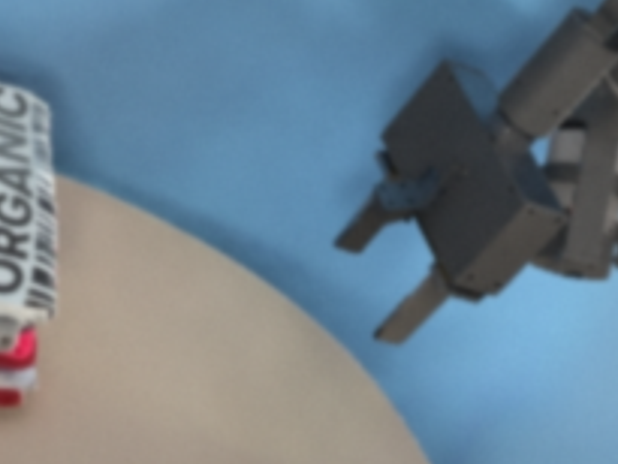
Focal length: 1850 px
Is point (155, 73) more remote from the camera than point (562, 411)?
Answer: No.
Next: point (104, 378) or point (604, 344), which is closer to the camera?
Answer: Point (104, 378) sits closer.
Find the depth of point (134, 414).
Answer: Estimated at 1.42m.
